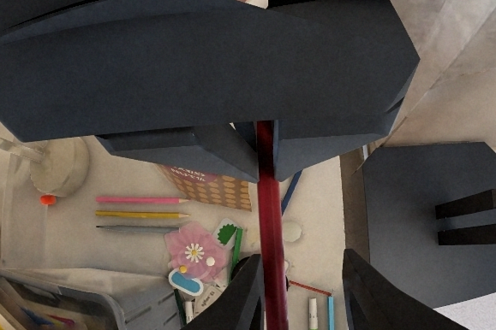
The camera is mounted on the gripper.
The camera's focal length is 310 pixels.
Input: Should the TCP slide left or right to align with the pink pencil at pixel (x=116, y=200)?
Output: Relative to my fingers, the pink pencil at pixel (x=116, y=200) is on my left.
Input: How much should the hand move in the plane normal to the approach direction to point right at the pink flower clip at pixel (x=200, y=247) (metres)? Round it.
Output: The sideways and vertical offset from the gripper's axis to the pink flower clip at pixel (x=200, y=247) is 0.10 m left and 0.17 m down.
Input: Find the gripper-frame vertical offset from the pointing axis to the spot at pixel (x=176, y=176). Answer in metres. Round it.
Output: In the end effector's frame, the vertical correction needed to align with the spot at pixel (x=176, y=176) is 0.08 m down.
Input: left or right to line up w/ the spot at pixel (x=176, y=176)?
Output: Relative to the end effector, the spot at pixel (x=176, y=176) falls on the left.
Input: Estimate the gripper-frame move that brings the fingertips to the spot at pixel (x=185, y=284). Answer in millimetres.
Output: The fingertips will meet the spot at pixel (x=185, y=284) after a gripper-frame move of 126 mm left, 217 mm down and 175 mm forward.
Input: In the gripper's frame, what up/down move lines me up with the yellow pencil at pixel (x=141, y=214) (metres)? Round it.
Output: For the arm to point straight at the yellow pencil at pixel (x=141, y=214), its up/down shift in gripper coordinates is 0.15 m down.
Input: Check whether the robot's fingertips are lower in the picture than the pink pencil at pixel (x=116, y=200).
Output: Yes.
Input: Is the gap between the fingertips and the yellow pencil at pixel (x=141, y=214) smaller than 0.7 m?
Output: Yes.
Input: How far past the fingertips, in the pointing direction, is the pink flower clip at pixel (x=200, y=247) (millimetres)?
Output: The along-axis distance from the fingertips to the pink flower clip at pixel (x=200, y=247) works out to 198 mm.
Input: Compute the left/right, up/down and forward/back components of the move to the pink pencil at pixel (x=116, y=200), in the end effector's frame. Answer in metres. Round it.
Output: The TCP reaches the pink pencil at pixel (x=116, y=200) after a tool-frame translation of 0.24 m left, 0.14 m down and 0.25 m forward.
